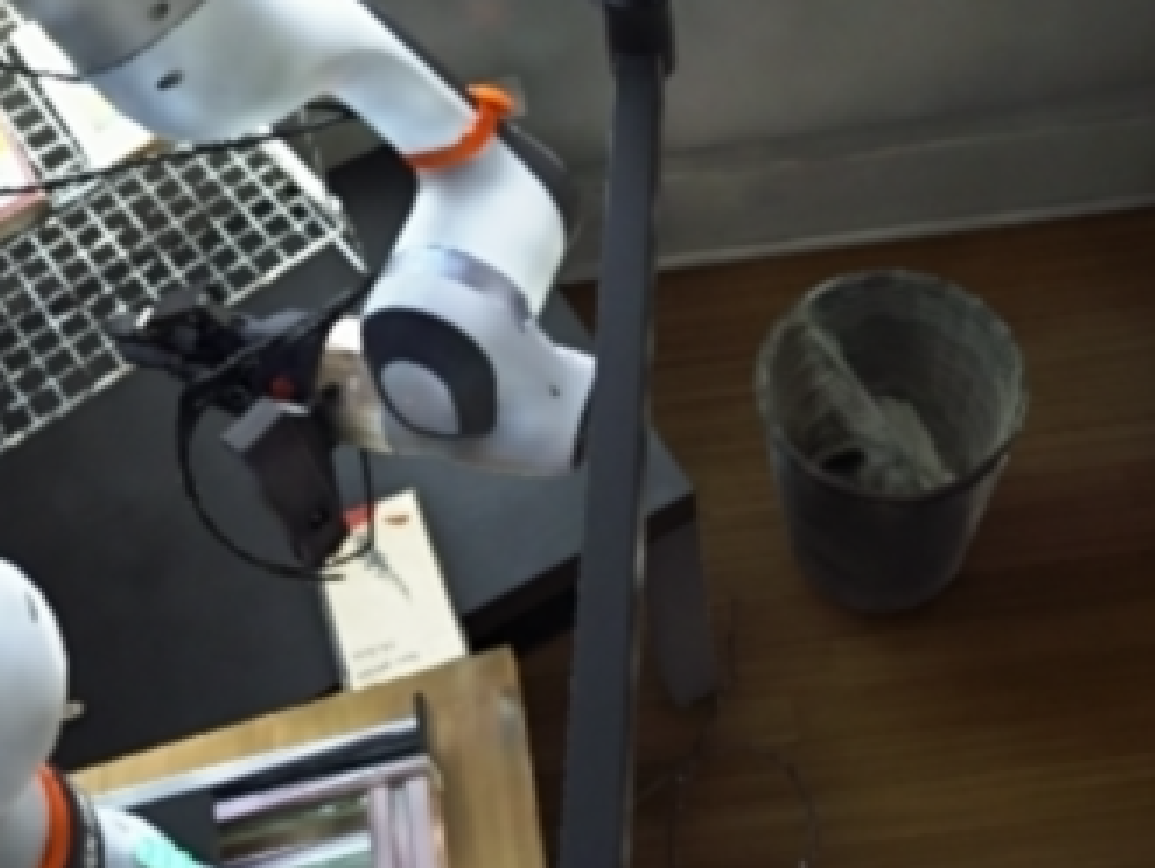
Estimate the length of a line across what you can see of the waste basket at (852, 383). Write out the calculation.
Real span ≈ 25.8 cm
Edge pixels: (756, 380), (993, 486)
Span in pixels = sqrt((993 - 756)^2 + (486 - 380)^2) = 260 px
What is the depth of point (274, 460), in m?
0.912
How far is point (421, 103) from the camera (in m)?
0.852
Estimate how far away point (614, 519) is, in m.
0.560
